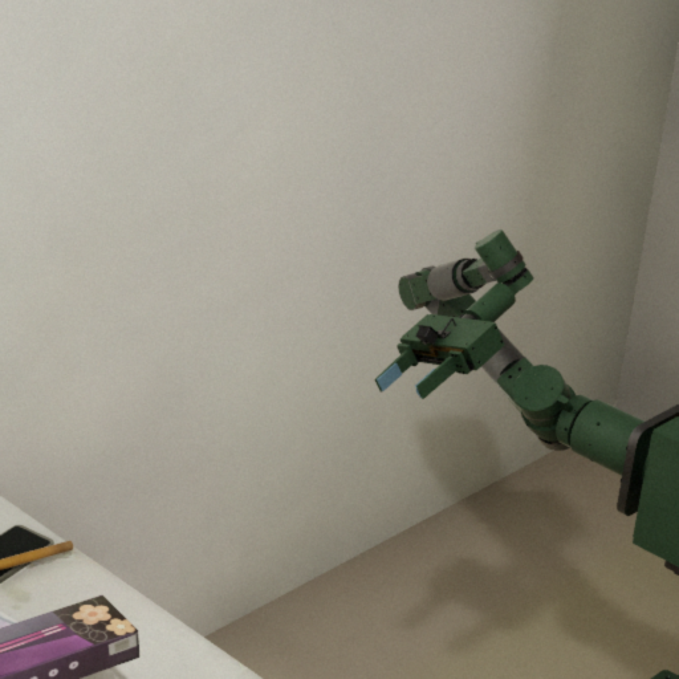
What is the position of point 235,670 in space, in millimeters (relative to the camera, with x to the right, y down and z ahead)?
(-145, 462, 2729)

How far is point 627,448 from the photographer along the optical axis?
296.8cm

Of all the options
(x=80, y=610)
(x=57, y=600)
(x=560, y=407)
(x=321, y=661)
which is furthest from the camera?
(x=321, y=661)

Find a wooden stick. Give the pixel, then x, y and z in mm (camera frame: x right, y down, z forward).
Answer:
[39, 552], at (-446, 316, 2902)

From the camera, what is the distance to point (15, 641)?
2.50m

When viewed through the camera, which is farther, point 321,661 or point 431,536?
point 431,536

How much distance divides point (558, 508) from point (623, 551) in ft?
0.69

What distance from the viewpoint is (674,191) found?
4.64 meters

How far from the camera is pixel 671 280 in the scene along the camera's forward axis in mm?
4721

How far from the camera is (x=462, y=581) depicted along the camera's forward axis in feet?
13.91

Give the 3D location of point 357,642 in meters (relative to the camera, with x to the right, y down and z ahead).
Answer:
(0.037, 0.621, 4.002)

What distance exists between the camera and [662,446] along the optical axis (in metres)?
2.92

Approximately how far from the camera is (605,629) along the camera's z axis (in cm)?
412.5

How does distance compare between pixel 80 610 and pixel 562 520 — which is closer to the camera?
pixel 80 610

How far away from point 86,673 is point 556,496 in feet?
7.37

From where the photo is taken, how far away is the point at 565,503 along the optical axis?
457.4 cm

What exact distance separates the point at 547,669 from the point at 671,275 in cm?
117.1

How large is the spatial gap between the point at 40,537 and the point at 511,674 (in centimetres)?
132.6
